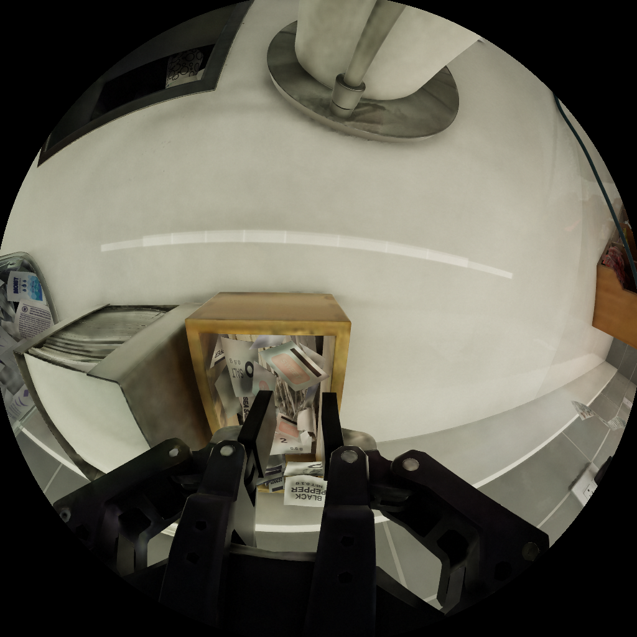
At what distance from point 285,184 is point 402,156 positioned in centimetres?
9.7

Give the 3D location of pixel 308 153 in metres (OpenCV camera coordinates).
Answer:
(-0.007, -0.121, 0.134)

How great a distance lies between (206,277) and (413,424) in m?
0.275

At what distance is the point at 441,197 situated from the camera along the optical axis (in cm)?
15.3

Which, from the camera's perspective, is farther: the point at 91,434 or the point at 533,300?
the point at 533,300

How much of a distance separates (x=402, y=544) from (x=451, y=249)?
282 millimetres

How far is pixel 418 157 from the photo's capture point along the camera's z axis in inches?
5.49

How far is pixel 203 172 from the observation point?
12.9cm

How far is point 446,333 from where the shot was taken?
199 millimetres

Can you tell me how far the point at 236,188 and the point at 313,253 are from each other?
0.076m

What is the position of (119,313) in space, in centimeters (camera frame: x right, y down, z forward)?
(-16.7, -0.4, 13.7)

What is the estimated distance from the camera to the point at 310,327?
11.3cm

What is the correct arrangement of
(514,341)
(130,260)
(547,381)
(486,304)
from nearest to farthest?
1. (130,260)
2. (486,304)
3. (514,341)
4. (547,381)

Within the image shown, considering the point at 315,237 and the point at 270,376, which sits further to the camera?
the point at 315,237

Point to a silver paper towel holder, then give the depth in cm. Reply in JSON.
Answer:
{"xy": [399, 119], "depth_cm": 11.3}

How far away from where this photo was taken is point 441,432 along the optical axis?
25.3 centimetres

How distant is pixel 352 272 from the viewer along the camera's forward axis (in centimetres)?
16.9

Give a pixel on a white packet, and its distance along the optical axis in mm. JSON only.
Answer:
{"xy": [285, 446], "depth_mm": 150}

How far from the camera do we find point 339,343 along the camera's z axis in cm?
11.8
